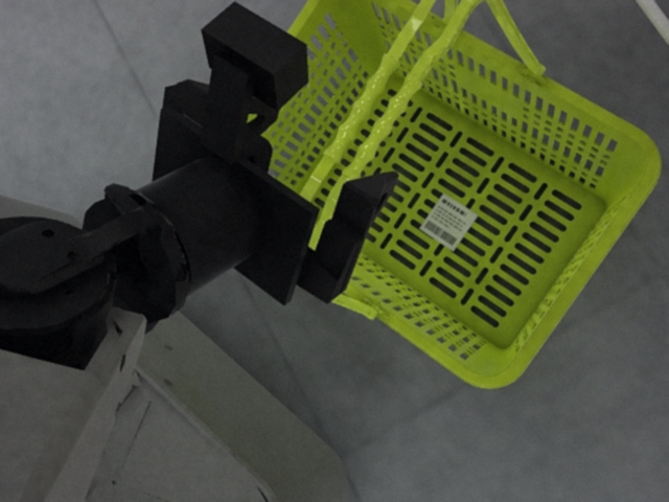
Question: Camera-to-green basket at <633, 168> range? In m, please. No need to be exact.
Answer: around 0.63 m

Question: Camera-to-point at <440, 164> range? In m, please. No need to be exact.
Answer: around 0.82 m

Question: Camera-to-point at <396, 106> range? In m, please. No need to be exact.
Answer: around 0.50 m

